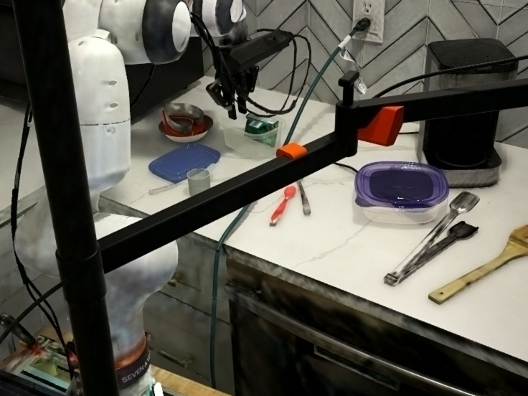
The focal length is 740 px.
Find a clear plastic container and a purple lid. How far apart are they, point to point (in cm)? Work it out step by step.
Clear plastic container: pixel (422, 214), depth ~ 136.0 cm
Purple lid: pixel (380, 193), depth ~ 141.4 cm
Gap in the image plane ~ 7.3 cm
Depth gap = 141.4 - 136.0 = 5.4 cm
Straight-line distance = sqrt(gap in the image plane**2 + depth gap**2) = sqrt(7.3**2 + 5.4**2) = 9.1 cm
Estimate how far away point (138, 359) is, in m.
1.174
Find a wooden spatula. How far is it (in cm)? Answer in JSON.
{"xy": [462, 283], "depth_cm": 122.9}
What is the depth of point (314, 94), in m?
1.892
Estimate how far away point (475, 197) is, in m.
1.315
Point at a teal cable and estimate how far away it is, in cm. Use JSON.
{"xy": [214, 383], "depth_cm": 150.0}
